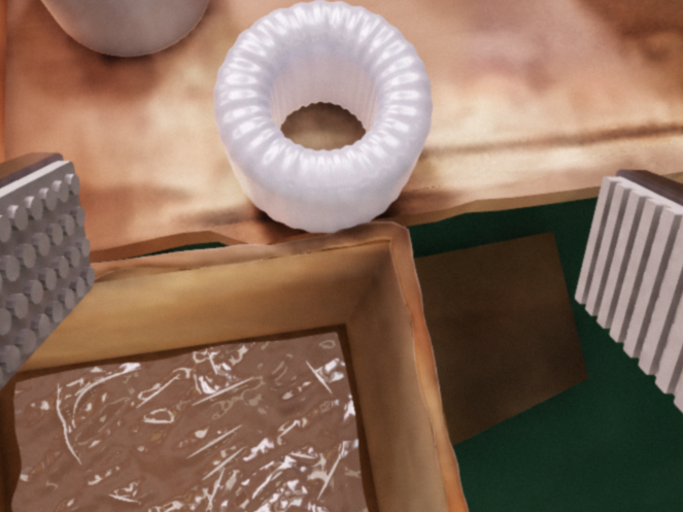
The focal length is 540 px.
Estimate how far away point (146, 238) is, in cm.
18.6
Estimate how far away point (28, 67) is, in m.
0.20
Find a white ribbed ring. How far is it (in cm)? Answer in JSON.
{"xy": [335, 38], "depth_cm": 15.8}
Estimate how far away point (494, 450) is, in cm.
88.2
